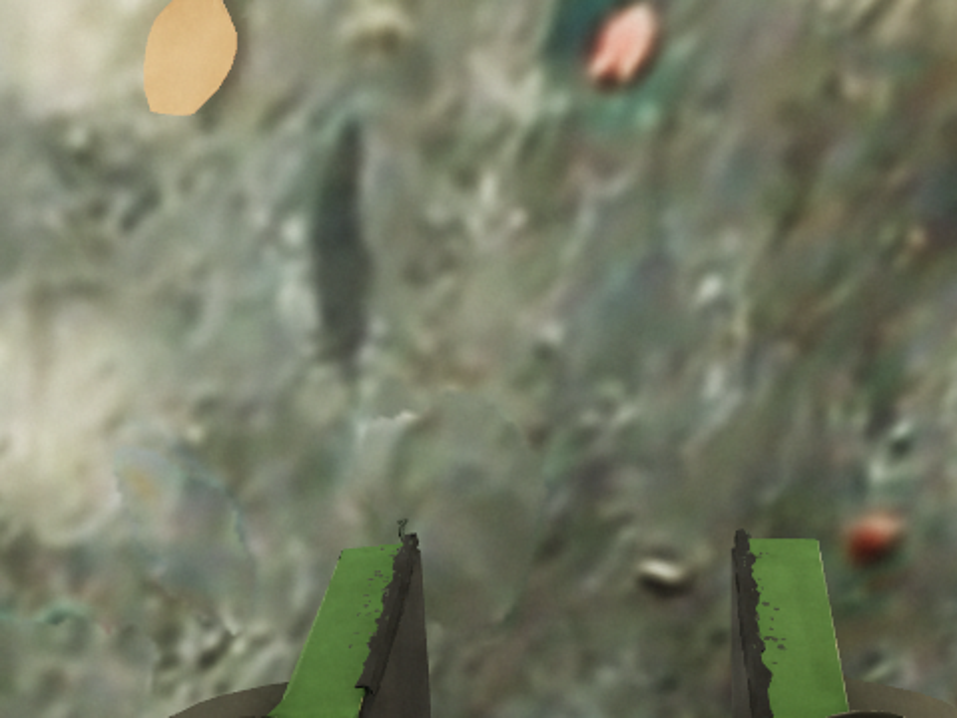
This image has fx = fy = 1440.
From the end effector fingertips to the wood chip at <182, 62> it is 4in.
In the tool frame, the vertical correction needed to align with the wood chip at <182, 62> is 2in up.
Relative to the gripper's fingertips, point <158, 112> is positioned 2in to the left, 2in up and 2in forward.
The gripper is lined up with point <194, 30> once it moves 2in to the left and 2in up.
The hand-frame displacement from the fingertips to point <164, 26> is 2in to the left, 2in up and 2in forward.
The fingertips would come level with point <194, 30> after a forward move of 2in.
